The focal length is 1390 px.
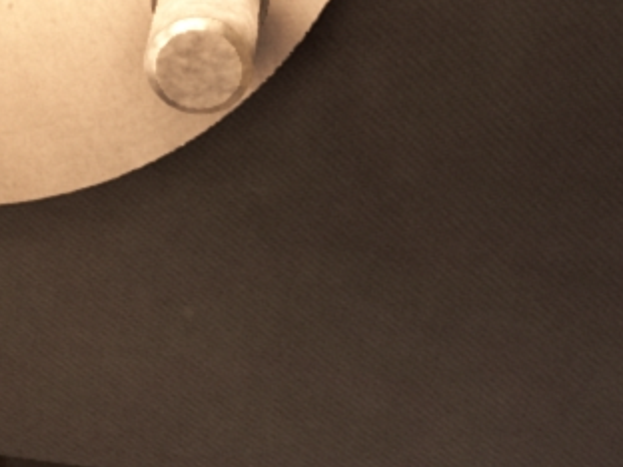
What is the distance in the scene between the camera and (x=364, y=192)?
0.753 ft

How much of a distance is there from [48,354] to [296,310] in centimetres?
4.5

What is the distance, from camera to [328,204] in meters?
0.23

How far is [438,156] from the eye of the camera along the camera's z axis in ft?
0.74

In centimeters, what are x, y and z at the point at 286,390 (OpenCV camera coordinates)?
(-0.5, 2.8, 25.0)

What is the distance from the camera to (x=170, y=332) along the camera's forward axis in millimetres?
244

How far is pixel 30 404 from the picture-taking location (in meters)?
0.25

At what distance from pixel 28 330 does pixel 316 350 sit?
51 millimetres

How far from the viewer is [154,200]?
9.06 inches

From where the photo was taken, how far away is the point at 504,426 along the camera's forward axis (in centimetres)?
25.4

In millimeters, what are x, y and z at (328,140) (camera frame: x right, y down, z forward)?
(3, -15, 225)

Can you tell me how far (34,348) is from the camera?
0.25 meters

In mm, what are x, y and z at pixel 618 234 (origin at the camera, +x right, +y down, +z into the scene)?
(50, 0, 234)

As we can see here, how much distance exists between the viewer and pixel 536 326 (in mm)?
243

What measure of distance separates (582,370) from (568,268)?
21mm

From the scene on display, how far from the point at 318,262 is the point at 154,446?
0.05 meters

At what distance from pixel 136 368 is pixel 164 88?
0.08 metres
